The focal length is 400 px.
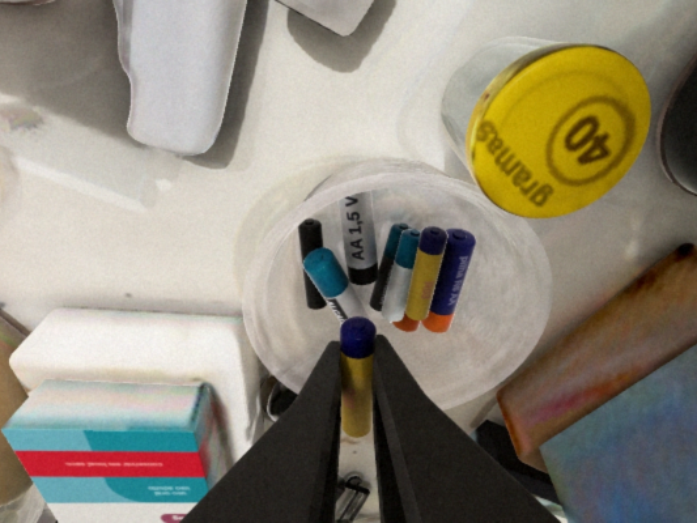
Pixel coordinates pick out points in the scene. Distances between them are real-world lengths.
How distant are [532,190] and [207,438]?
6.14 inches

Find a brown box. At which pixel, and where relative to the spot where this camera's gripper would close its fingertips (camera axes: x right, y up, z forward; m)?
(620, 351), offset (0.114, -0.012, 0.057)

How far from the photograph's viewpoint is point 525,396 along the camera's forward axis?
20.2 centimetres

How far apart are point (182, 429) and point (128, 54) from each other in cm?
12.7

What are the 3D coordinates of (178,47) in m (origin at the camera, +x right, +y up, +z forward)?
(-0.046, 0.058, 0.109)

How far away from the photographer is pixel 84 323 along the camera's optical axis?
0.182m

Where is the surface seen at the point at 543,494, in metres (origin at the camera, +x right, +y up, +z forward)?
(0.111, -0.133, 0.228)

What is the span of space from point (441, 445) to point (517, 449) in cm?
15.9

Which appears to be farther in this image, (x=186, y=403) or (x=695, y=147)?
(x=186, y=403)

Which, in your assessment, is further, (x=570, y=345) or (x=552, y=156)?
(x=570, y=345)

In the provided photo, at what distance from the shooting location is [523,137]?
0.099m

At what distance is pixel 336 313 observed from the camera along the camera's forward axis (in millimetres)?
172

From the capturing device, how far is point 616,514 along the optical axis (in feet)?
0.465

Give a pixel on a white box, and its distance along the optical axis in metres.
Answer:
(168, 354), 0.171 metres

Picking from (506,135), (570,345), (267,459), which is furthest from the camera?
(570,345)

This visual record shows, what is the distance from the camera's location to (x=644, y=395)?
15.4 centimetres

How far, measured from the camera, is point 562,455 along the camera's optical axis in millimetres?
169

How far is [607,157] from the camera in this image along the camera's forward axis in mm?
101

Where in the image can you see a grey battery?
[357,260]

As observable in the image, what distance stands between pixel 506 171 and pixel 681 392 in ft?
0.369
